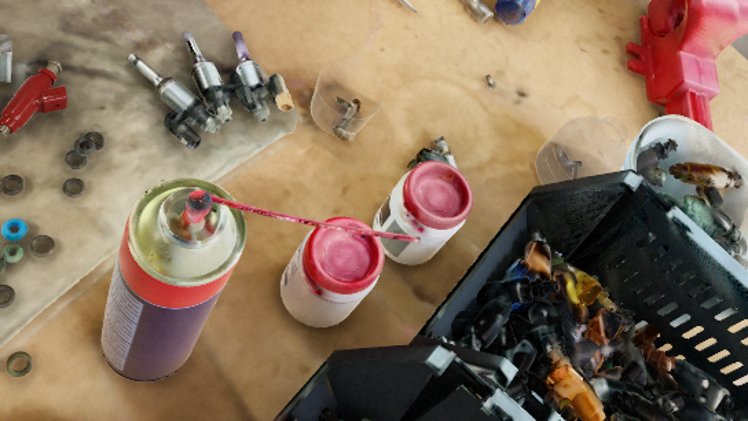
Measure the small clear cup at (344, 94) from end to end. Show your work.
Actual span ≈ 5.9 cm
Opposite edges: (319, 125), (368, 68)
Span in pixels = sqrt((368 - 319)^2 + (125 - 68)^2) = 75 px
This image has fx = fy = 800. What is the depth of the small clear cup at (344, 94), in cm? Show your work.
Distance from the camera = focal length * actual span / span in pixels = 800 * 5.9 / 75 = 62.9 cm
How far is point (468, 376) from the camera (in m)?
0.426
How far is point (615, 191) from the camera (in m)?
0.548
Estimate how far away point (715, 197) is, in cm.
62.5
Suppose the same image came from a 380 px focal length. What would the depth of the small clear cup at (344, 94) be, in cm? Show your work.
Distance from the camera = focal length * actual span / span in pixels = 380 * 5.9 / 75 = 29.9 cm
